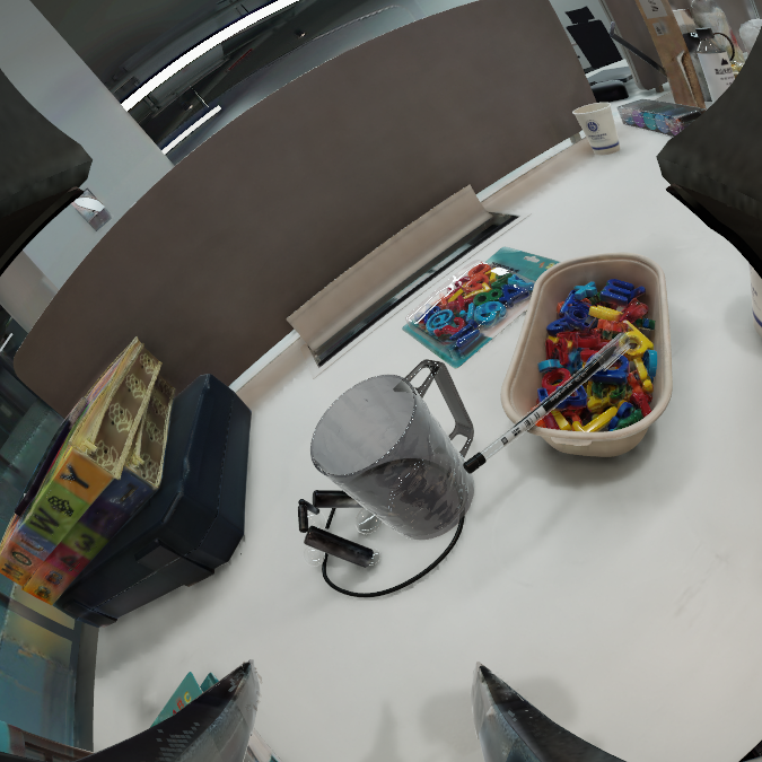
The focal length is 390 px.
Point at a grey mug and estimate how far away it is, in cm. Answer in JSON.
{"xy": [388, 463], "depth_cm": 20.5}
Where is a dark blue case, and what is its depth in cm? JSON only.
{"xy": [207, 535], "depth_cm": 34.5}
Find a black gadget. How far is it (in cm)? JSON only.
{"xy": [320, 553], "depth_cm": 29.1}
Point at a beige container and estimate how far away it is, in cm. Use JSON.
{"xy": [525, 353], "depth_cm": 26.4}
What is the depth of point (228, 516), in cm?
37.0
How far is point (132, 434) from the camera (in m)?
0.368
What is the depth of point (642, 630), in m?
0.149
